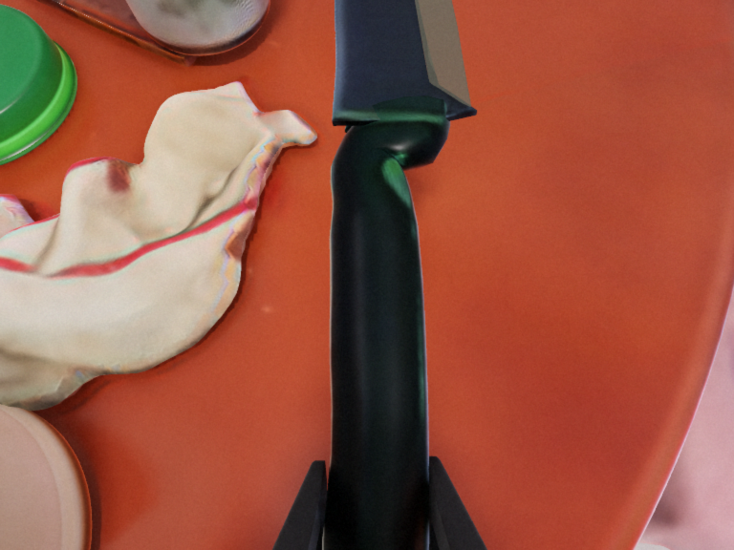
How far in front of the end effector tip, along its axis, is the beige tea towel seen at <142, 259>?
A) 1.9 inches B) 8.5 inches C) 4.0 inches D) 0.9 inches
C

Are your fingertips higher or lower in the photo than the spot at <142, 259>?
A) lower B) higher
A

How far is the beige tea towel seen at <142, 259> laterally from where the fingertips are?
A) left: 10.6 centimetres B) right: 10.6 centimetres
A

